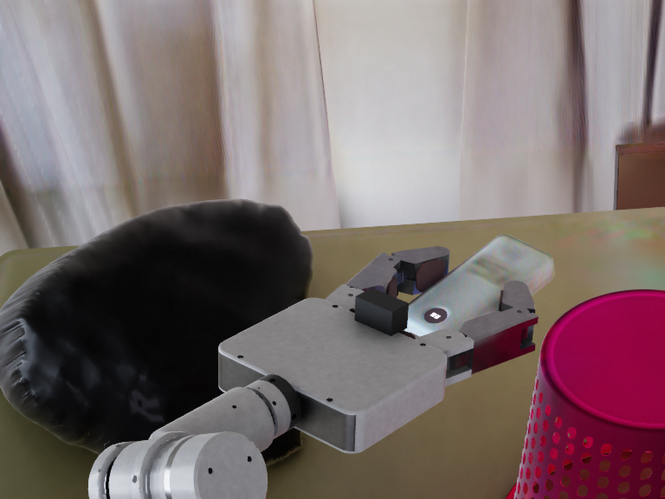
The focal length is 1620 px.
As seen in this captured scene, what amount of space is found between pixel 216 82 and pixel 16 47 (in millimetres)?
352

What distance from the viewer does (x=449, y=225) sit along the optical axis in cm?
203.7

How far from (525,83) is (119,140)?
723 mm

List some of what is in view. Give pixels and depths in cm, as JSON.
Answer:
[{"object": "pink wastebasket", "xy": [611, 389], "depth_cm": 141.8}]

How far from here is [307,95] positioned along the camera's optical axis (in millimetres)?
2842

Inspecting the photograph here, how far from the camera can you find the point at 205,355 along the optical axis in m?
1.654

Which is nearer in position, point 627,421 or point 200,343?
point 627,421

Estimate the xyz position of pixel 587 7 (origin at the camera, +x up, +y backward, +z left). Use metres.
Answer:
(0.409, -2.744, -0.431)

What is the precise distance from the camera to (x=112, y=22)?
2.798m

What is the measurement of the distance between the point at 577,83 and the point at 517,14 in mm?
160

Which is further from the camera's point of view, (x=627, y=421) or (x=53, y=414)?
(x=53, y=414)

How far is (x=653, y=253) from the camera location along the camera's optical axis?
1.962 meters

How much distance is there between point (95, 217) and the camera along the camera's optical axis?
9.720 ft

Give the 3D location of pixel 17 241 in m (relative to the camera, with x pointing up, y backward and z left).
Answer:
(0.015, -2.883, 0.559)

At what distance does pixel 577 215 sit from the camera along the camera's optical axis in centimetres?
203.4

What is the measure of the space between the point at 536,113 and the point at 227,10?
0.616 metres

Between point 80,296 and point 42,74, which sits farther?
point 42,74

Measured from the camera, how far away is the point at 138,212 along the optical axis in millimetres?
2964
